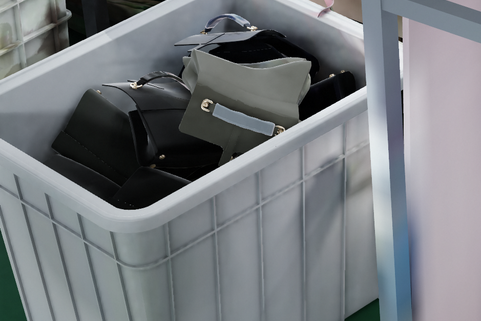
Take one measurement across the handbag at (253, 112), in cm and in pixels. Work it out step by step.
Actual size ≈ 22.5 cm
Opposite edges: (188, 105), (299, 117)
Apparent size = √((299 − 188)² + (117 − 105)²) = 112 px
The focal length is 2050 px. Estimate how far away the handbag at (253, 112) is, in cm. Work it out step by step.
Depth = focal length × actual size / apparent size = 2050 × 22.5 / 112 = 411.8 cm
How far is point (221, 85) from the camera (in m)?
4.097
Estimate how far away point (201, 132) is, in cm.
409.8
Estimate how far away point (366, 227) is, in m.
4.405
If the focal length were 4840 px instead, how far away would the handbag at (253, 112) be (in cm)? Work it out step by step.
Depth = focal length × actual size / apparent size = 4840 × 22.5 / 112 = 972.3 cm
